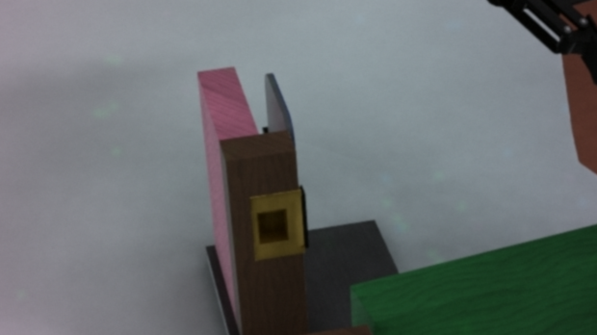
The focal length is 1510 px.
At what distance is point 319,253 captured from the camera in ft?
3.027

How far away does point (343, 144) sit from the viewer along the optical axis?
3.466 feet

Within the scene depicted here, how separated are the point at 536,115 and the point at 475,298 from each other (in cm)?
42.5

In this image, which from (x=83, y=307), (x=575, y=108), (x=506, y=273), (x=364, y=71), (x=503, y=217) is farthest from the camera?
(x=575, y=108)

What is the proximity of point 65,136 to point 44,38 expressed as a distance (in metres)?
0.174

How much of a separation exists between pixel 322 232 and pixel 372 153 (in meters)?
0.118

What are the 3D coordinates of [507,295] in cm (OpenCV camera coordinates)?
(9.4, 5.7, 67.8)

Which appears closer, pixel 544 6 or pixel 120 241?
pixel 544 6

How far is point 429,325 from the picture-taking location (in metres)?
0.671

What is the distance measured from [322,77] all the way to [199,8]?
17.3 centimetres

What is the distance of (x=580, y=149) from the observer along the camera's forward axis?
2515 mm

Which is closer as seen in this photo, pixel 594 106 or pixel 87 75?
pixel 87 75

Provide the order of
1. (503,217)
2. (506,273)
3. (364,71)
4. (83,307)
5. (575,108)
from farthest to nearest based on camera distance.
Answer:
(575,108)
(364,71)
(503,217)
(83,307)
(506,273)

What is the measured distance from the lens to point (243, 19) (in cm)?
124.6

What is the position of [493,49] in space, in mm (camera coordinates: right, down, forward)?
(151, -91, 1171)

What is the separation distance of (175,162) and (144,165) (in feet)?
0.070

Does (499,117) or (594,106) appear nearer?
(499,117)

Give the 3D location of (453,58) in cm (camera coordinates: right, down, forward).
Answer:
(11.9, -8.4, 116.2)

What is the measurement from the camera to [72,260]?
0.950 meters

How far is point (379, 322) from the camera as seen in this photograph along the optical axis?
2.167 feet

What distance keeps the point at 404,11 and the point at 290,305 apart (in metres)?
0.463

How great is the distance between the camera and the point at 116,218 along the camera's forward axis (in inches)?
39.01

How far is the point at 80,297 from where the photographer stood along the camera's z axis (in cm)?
91.4
